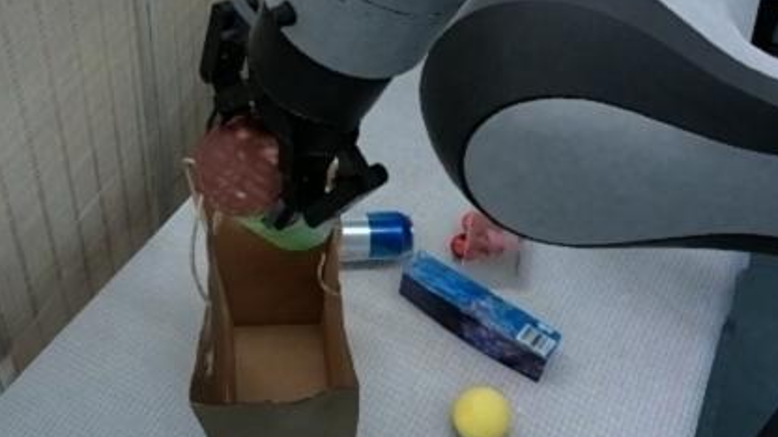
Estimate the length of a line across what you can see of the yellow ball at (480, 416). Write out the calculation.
Real span ~ 6.2 cm
Opposite edges: (456, 429), (506, 403)
Apparent span = sqrt((506 - 456)**2 + (429 - 403)**2) = 56 px
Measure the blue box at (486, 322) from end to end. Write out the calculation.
Real span ~ 20.9 cm
Opposite edges: (403, 272), (551, 361)
Apparent span = sqrt((551 - 403)**2 + (361 - 272)**2) = 173 px
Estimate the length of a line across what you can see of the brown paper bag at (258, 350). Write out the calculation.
Real span ~ 13.1 cm
Opposite edges: (196, 352), (349, 349)
Apparent span = sqrt((349 - 196)**2 + (352 - 349)**2) = 153 px
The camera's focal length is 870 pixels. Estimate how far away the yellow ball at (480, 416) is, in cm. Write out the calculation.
Depth = focal length * real span / apparent span = 870 * 6.2 / 56 = 96.3 cm
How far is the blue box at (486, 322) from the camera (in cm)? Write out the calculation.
Depth = focal length * real span / apparent span = 870 * 20.9 / 173 = 105.1 cm
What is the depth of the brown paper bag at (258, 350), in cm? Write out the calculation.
Depth = focal length * real span / apparent span = 870 * 13.1 / 153 = 74.5 cm
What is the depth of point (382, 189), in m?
1.281
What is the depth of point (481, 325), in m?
1.057
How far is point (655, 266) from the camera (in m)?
1.207
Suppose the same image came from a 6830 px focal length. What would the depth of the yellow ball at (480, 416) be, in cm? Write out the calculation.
Depth = focal length * real span / apparent span = 6830 * 6.2 / 56 = 756.2 cm
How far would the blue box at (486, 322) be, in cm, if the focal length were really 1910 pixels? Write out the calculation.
Depth = focal length * real span / apparent span = 1910 * 20.9 / 173 = 230.7 cm
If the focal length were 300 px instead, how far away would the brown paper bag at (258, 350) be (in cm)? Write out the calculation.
Depth = focal length * real span / apparent span = 300 * 13.1 / 153 = 25.7 cm
